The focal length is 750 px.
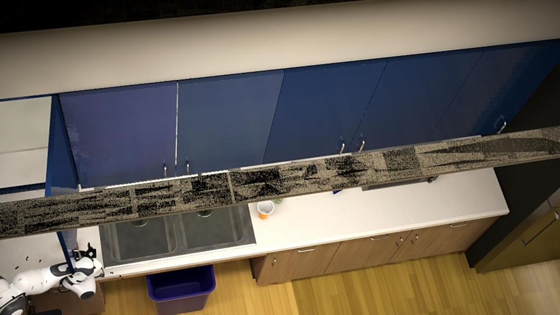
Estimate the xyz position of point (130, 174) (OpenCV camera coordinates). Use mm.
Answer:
(-713, 82, 3592)

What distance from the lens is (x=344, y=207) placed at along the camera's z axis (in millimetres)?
4394

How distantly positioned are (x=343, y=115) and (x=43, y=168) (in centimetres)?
143.7

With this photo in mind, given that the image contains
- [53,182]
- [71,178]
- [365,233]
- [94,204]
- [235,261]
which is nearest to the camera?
[94,204]

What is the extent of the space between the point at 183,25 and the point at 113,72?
1.184ft

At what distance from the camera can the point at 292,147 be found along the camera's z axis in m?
3.705

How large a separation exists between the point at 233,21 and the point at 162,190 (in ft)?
2.439

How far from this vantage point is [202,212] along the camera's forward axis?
4.442m

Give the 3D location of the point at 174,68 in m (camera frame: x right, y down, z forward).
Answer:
(-0.408, -0.345, 2.923)

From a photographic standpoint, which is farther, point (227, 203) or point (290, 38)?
point (290, 38)

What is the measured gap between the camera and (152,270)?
4.095 metres

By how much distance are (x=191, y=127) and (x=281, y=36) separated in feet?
2.192

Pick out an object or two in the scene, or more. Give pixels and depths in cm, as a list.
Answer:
- low door [409, 235]: 464.0 cm
- cupboard door [331, 107]: 342.4 cm
- cabinet door [63, 175]: 306.4 cm

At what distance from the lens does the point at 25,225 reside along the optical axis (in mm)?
2226

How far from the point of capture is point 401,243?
4625 mm

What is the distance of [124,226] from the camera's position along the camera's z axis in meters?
4.299

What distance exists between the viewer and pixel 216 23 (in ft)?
8.933

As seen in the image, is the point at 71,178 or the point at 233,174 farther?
the point at 71,178
